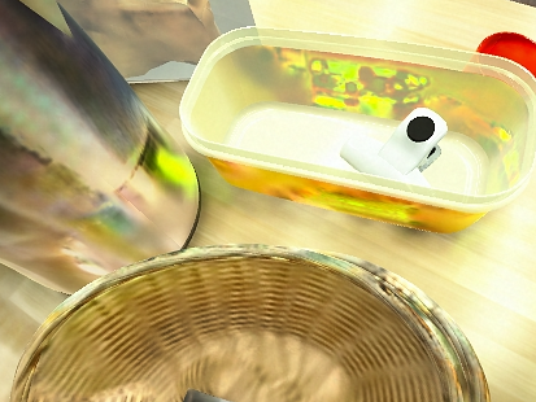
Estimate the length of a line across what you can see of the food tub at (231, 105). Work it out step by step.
True span ≈ 12.2 cm
Edge pixels: (343, 212), (375, 37)
Span in the image = √((375 − 343)² + (212 − 37)²) = 178 px
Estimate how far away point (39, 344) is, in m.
0.18
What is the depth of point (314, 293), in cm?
19.5
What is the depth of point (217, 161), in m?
0.26
